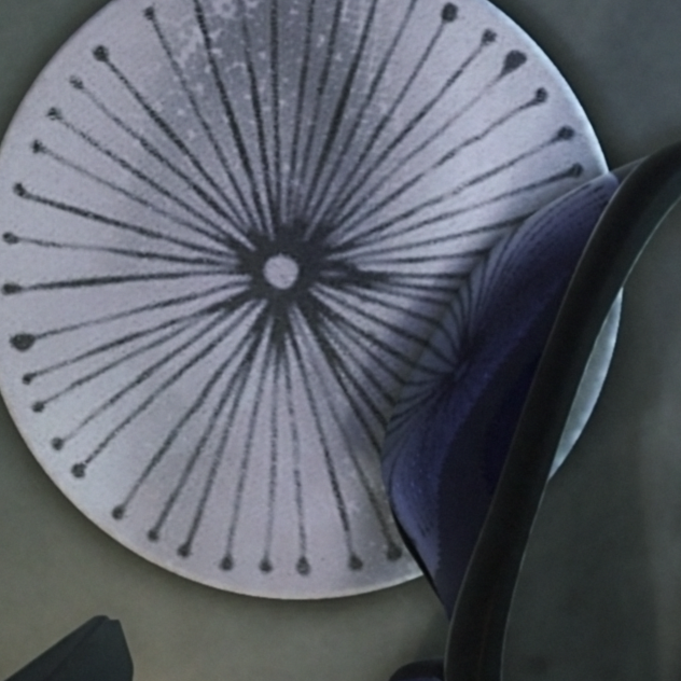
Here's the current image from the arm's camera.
what depth is the sunglasses located at (443,500) at
In centimetres, please.
Answer:
13.1 cm.
Less than 7 cm from the camera: is that where the white round disc located at (206,282) is? Reply YES or NO.
Answer:
NO.
Find the depth of the point at (384,560). In centimetres, please.
Answer:
15.9 cm.
